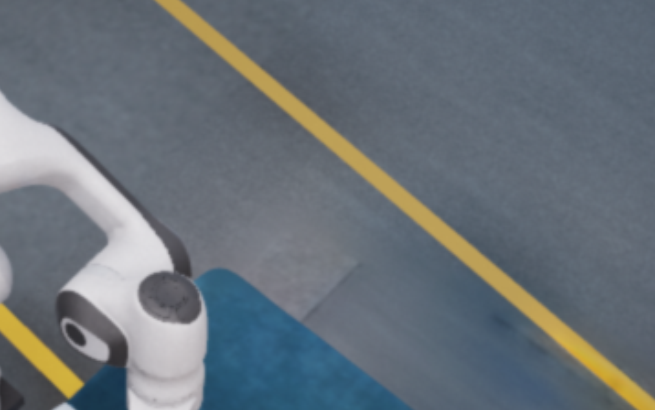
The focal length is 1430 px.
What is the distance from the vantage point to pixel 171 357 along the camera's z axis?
5.082ft

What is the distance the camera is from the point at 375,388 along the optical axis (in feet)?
7.003

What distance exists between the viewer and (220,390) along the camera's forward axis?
2110 millimetres

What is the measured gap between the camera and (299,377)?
213.2 cm

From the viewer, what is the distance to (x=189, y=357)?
1.561 m

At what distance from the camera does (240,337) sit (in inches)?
84.93

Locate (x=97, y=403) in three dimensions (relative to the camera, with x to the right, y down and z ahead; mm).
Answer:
(-335, 290, 2081)

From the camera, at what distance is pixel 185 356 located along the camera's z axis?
1.555 m

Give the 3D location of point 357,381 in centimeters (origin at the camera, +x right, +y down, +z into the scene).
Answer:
(4.5, 26.3, 213.8)

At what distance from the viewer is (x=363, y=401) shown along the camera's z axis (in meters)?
2.122

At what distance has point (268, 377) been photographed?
2.128m

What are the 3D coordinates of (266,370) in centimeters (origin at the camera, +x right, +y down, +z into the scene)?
(-9.2, 24.7, 213.3)
